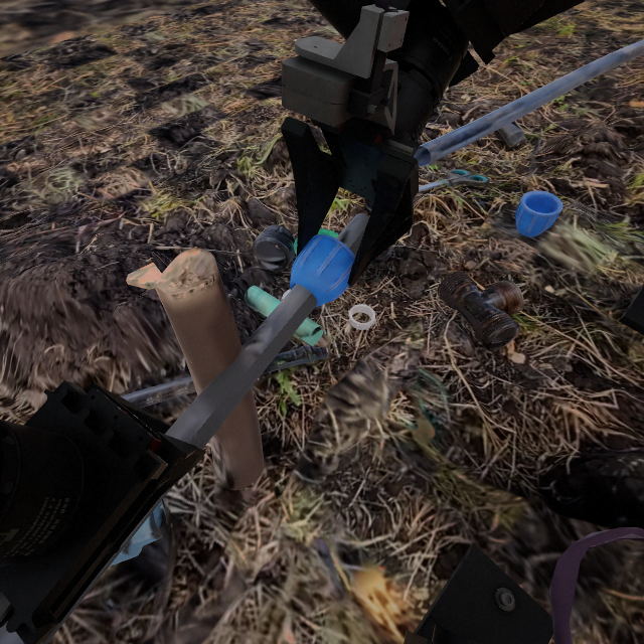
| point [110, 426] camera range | 0.204 meters |
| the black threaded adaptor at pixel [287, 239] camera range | 0.521 meters |
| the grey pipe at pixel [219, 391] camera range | 0.283 meters |
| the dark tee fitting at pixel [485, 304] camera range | 0.449 meters |
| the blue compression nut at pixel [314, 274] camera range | 0.322 meters |
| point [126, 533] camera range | 0.220 meters |
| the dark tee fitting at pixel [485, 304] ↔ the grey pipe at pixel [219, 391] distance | 0.323 meters |
